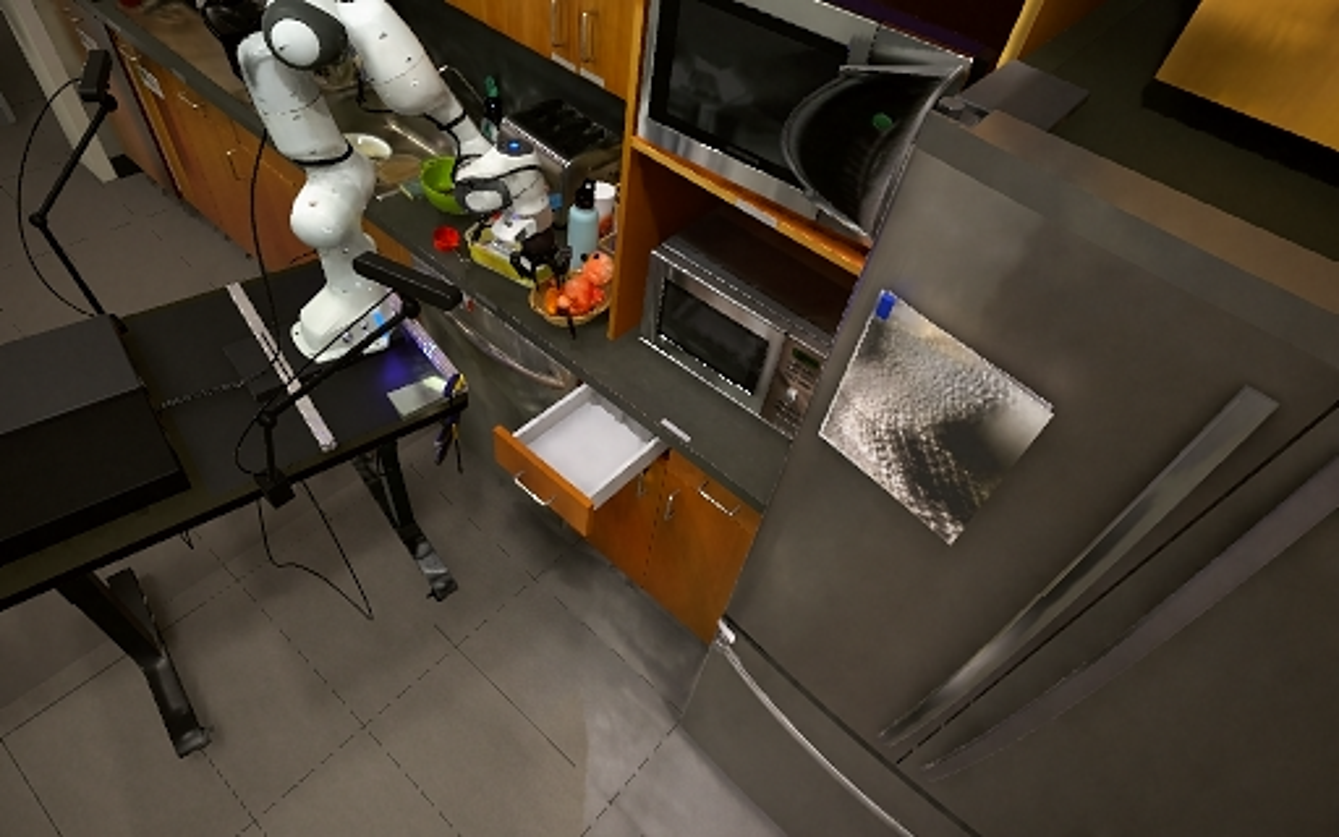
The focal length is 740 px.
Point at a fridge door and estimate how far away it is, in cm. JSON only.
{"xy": [1086, 299], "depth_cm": 67.6}
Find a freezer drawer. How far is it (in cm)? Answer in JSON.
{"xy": [754, 699], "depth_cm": 159.7}
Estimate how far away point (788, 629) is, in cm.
134.6
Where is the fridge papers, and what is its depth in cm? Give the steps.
Location: (974, 432)
Endpoints: (847, 368), (1003, 476)
Apparent size = √((1003 - 847)² + (476 - 368)²) = 190 px
Physical size ≈ 22.0 cm
Depth = focal length · physical size / apparent size = 740 · 22.0 / 190 = 85.7 cm
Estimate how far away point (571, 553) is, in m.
2.350
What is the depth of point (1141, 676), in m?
0.863
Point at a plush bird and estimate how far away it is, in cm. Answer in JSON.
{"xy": [576, 289], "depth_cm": 171.5}
